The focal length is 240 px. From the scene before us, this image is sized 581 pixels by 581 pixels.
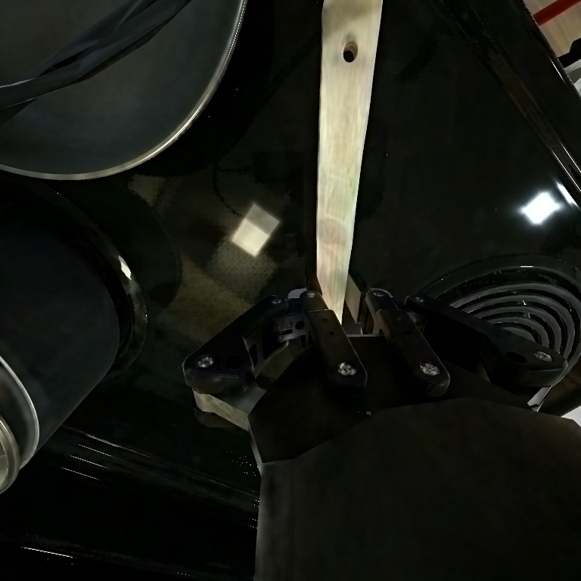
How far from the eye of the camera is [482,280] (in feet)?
0.847

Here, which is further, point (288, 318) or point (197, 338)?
point (197, 338)

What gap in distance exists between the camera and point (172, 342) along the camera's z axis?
245 millimetres

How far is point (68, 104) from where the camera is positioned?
0.144 metres

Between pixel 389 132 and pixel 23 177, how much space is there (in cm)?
26.5

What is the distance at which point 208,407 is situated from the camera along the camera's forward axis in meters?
0.083

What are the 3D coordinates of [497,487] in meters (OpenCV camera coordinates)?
(0.026, 0.025, 0.030)

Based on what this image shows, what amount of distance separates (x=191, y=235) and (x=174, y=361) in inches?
5.59

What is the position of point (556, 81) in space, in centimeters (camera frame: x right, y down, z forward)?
(17.1, -13.4, 15.4)

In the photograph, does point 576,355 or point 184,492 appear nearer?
point 576,355

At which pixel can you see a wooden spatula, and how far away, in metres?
(347, 111), 0.121 metres

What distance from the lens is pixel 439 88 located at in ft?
0.525

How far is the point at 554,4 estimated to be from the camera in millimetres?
339

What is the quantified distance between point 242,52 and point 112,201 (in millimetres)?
139

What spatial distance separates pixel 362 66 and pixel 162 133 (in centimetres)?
11.3

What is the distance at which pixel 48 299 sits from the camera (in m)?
0.148

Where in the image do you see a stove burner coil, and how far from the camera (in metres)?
[514,296], 0.217 metres

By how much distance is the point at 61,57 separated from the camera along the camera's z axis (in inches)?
2.64

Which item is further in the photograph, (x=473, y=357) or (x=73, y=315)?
(x=73, y=315)
